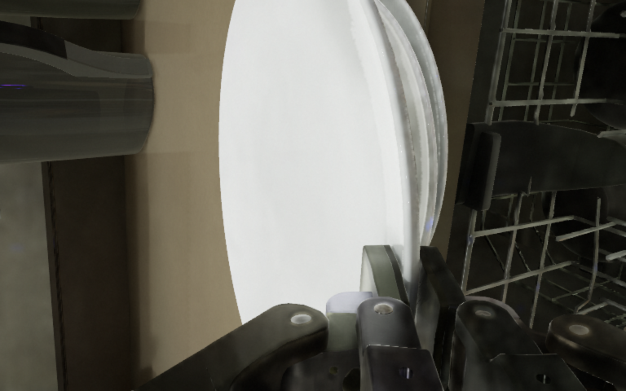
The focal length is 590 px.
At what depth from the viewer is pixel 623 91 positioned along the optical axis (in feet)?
2.561

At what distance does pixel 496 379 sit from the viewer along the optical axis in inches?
4.10

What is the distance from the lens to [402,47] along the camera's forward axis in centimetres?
26.6

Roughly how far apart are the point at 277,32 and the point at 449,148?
0.127 m

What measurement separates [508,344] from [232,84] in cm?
22.1

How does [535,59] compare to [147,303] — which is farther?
[535,59]

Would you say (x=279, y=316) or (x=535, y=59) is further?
(x=535, y=59)

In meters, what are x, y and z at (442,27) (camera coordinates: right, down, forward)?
(0.066, -0.086, 0.299)

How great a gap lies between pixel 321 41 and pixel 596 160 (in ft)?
1.329

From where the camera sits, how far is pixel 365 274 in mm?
163

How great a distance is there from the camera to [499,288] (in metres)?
0.911

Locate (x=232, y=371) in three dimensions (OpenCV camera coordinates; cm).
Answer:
(-1.4, 3.0, 10.1)

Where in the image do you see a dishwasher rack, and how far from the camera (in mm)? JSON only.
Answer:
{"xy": [504, 92], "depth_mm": 875}

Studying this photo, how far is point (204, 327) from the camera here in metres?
0.622

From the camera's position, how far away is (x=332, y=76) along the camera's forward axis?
0.205 metres

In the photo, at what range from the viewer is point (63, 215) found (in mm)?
826

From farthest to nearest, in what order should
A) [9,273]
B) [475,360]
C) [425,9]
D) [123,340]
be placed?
[123,340] > [9,273] > [425,9] > [475,360]

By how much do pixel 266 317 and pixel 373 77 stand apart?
0.081 meters
